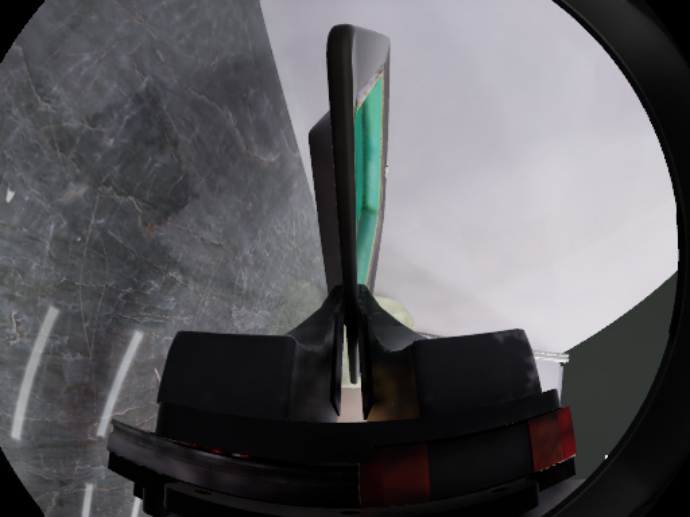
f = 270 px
Give the depth of the square plate seen at (349, 152) relative to the camera. Use cm. A rough figure will do. Reply in plain English. -> The square plate seen at (349, 152) has a depth from the camera of 6 centimetres.
Give me the depth of point (65, 238). Use cm. A rough figure will do. Reply in plain English. -> As far as I can tell, point (65, 238) is 11 centimetres from the camera.
Check: point (95, 203) nearer than 30 centimetres to camera? Reply YES or NO. -> YES.
Check: point (131, 399) nearer than 7.8 centimetres to camera? Reply YES or NO. -> NO.
Which one is closer up, point (237, 116) or point (148, 418)? Reply in plain English. -> Out of point (237, 116) and point (148, 418), closest to the camera is point (148, 418).
Now find how far the square plate seen at (349, 152) is from point (228, 430). Use cm. A rough figure will do. Reply in plain English. -> Point (228, 430) and the square plate seen at (349, 152) are 6 centimetres apart.
What depth does the camera see point (228, 430) at in cm? A rough figure will do. Reply in plain English. -> The estimated depth of point (228, 430) from the camera is 3 centimetres.
Give the depth of point (84, 112) relative to the camera. Use cm. A rough figure will do. Reply in plain English. -> The photo places point (84, 112) at a depth of 10 centimetres.
